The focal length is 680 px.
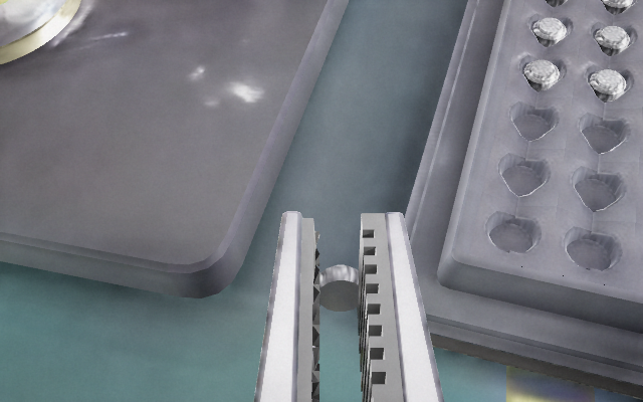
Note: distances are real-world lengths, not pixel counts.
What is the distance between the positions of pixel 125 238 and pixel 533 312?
9.9cm

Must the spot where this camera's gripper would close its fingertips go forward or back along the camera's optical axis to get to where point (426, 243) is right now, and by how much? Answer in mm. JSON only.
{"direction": "forward", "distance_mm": 49}

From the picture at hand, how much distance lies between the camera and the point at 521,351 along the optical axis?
15.8cm

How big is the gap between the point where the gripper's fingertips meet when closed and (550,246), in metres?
0.061

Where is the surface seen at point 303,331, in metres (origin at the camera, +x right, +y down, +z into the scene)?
(-0.003, 0.019, 0.100)

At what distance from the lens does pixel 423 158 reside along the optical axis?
194mm

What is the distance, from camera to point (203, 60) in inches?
7.81

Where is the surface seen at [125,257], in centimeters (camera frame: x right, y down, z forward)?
(-4.6, 1.3, 16.0)

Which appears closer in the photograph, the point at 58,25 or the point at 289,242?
the point at 289,242

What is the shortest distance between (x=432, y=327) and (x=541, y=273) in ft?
0.093

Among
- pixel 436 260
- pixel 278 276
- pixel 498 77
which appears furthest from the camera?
pixel 498 77

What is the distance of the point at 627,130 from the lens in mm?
180

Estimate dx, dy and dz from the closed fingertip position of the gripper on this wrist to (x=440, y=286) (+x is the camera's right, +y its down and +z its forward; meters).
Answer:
(0.026, 0.010, 0.041)

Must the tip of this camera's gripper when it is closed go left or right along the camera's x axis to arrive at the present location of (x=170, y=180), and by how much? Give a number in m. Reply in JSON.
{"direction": "left", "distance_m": 0.042}

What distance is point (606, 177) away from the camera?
17.5cm

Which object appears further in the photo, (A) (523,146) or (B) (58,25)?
(B) (58,25)

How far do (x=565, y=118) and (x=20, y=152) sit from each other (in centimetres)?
14.7

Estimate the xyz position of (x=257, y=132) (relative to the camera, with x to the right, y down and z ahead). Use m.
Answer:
(-0.017, -0.018, 0.180)

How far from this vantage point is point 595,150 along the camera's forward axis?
0.182 meters

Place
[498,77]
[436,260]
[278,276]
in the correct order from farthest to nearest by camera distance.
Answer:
1. [498,77]
2. [436,260]
3. [278,276]

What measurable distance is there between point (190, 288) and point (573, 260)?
93 mm

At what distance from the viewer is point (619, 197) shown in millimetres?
169

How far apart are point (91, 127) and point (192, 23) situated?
0.047 meters

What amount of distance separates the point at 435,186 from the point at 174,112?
0.075 metres

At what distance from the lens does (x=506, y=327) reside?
160 mm

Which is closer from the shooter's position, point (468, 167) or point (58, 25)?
point (468, 167)

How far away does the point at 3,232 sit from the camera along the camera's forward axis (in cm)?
16.7
